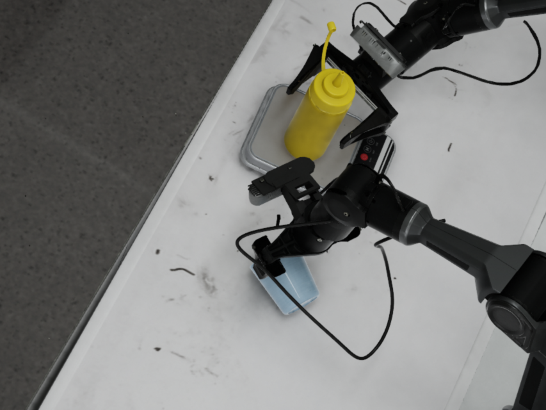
How far is the yellow squeeze bottle cap at <333, 92> from where the picture was taken?
261 cm

What distance is the point at <359, 371> from the camera at?
267 cm

How far off is the point at <326, 64> from the point at <168, 95>?
31 cm

So how far away from us is the point at <36, 120> in this picture?
262 cm

What's the z-distance of the point at <385, 191> from the camera?
239 cm

What's the 3D distance the yellow squeeze bottle cap at <333, 92> to the point at <359, 371>?
39 cm

Estimate how far from the lens the point at <326, 64> is.
288 cm

